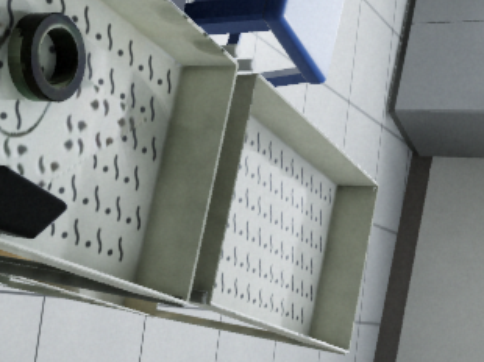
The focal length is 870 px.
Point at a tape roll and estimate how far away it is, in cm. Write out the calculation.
Location: (32, 78)
Endpoints: (46, 12), (46, 101)
Span in pixels = 101 - 12 = 89 px
True span ~ 5.3 cm
Depth = focal length * true span / span in pixels = 870 * 5.3 / 89 = 51.8 cm
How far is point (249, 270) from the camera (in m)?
0.83
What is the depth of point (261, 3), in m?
1.71
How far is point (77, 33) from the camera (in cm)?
55.0
